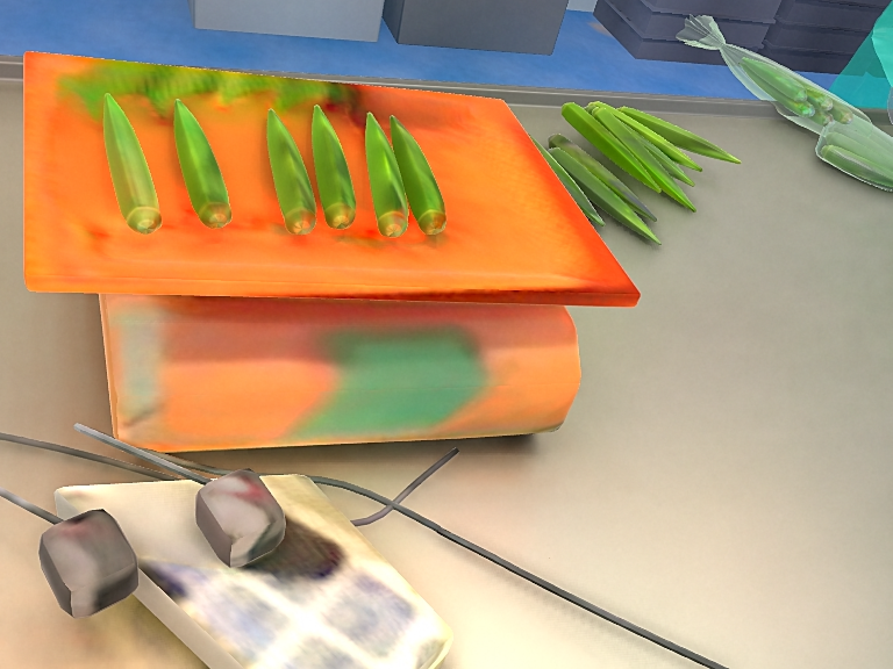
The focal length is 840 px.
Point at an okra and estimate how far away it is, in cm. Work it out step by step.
Position in the image: (122, 158)
Endpoints: (109, 169), (145, 158)
Size in the image = sqrt((145 - 109)**2 + (169 - 158)**2) = 38 px
Real size ~ 2.0 cm
Depth = focal length * real size / size in the image = 840 * 2.0 / 38 = 44.2 cm
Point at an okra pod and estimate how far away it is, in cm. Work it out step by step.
Position in the image: (652, 168)
Endpoints: (596, 107), (694, 212)
Size in the image = sqrt((694 - 596)**2 + (212 - 107)**2) = 144 px
Real size ~ 14.3 cm
Depth = focal length * real size / size in the image = 840 * 14.3 / 144 = 83.4 cm
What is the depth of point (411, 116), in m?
0.594
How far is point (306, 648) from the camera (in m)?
0.372
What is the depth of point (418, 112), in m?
0.597
